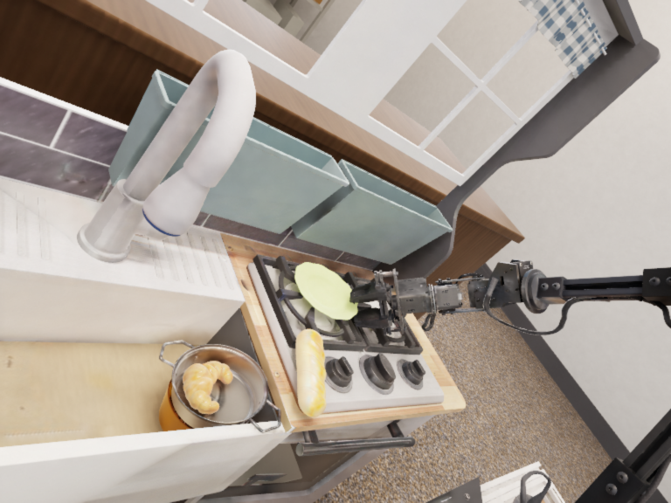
Query: What's the z-distance of the light green plate at 326,287 from the camera? Use a full sentence.
Result: As far as I can tell, the light green plate at 326,287 is 25.5 in from the camera.
Query: Find the distance between the bread at 312,372 and the croissant at 202,387. Use a full sentence.
Result: The vector from the bread at 312,372 to the croissant at 202,387 has a length of 4.4 in.
Query: Find the depth of the bread at 312,372. Use a full sentence.
Result: Measured from the camera, the bread at 312,372 is 19.9 in away.
Query: Distance of the spot at pixel 114,40 from the lens? Use a full sentence.
Result: The estimated depth of the spot at pixel 114,40 from the camera is 21.3 in.
Query: Is the stove knob at 411,368 set back farther from the camera than the spot at pixel 446,354?
Result: no
Query: What's the range from the camera to the faucet at 161,203? Use a full sentence.
Result: The estimated depth of the faucet at 161,203 from the camera is 12.7 in.
